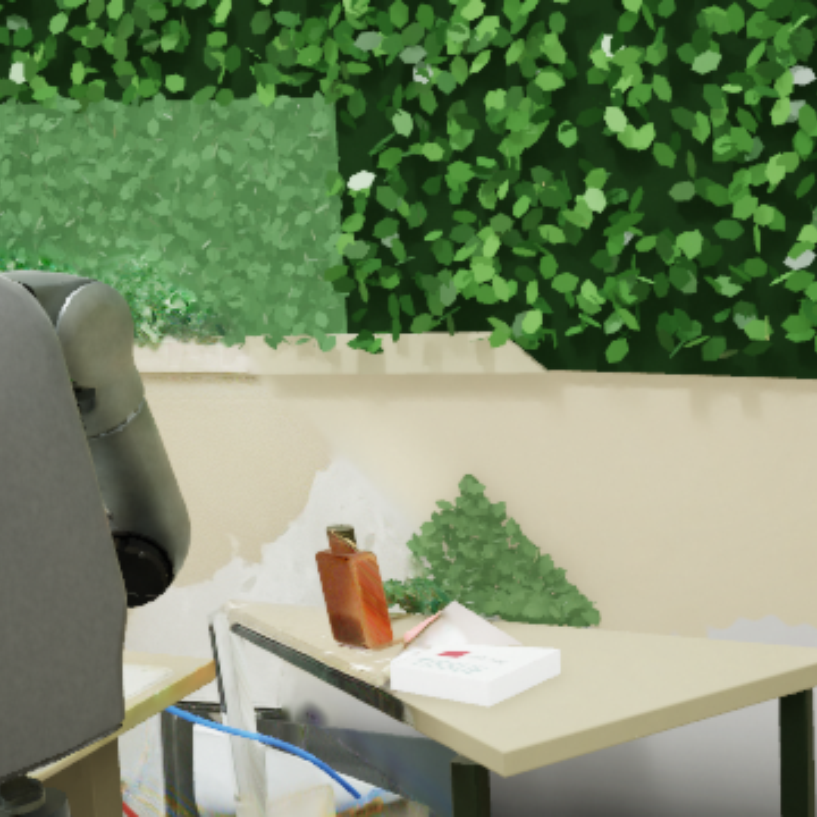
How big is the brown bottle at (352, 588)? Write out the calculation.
True span ≈ 8.8 cm
Edge pixels: (342, 542), (365, 648)
Span in the image = sqrt((365 - 342)^2 + (648 - 542)^2) = 108 px
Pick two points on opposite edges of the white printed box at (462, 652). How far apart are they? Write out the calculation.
True span ≈ 11.9 cm
Edge pixels: (406, 642), (560, 670)
Span in the image = sqrt((560 - 406)^2 + (670 - 642)^2) = 157 px
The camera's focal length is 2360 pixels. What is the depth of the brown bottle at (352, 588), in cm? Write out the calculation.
Distance from the camera = focal length * true span / span in the image = 2360 * 8.8 / 108 = 192.3 cm
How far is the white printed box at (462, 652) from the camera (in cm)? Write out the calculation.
Distance from the camera = focal length * true span / span in the image = 2360 * 11.9 / 157 = 178.9 cm
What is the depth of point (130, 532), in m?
1.59
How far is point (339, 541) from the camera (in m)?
1.86
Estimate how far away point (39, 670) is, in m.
1.38
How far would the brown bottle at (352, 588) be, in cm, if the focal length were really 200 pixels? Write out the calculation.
Distance from the camera = focal length * true span / span in the image = 200 * 8.8 / 108 = 16.3 cm
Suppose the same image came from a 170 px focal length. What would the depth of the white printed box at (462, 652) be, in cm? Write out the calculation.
Distance from the camera = focal length * true span / span in the image = 170 * 11.9 / 157 = 12.9 cm
